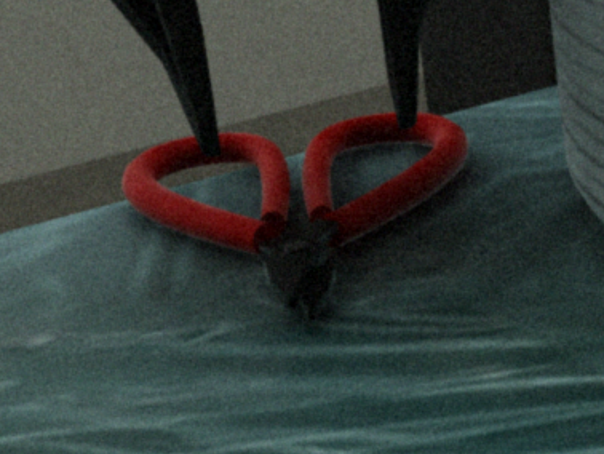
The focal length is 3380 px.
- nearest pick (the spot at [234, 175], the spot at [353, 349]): the spot at [353, 349]
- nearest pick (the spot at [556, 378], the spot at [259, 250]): the spot at [556, 378]
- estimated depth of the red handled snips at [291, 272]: 67.0 cm
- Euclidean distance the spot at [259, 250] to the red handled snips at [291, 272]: 3.6 cm
